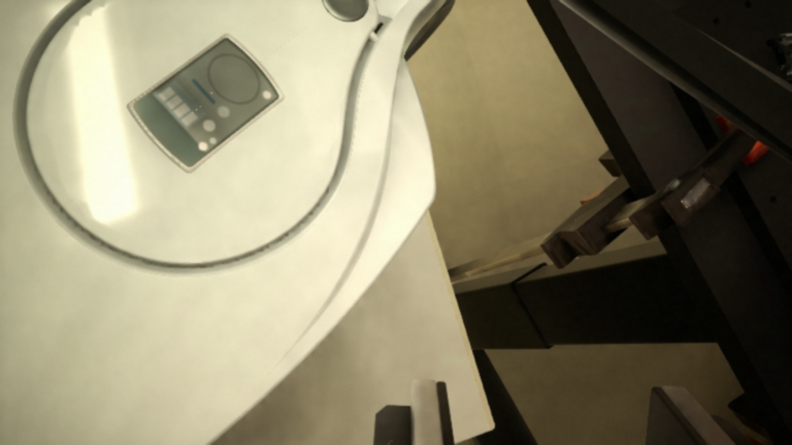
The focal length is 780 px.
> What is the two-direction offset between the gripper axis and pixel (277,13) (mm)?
left 66 millimeters; up 88 millimeters
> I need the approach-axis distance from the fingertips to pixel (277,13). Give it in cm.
7.6 centimeters
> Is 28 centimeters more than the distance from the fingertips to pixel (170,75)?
yes
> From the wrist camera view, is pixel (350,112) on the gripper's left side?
yes
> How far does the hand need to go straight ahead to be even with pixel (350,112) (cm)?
7.3 centimeters
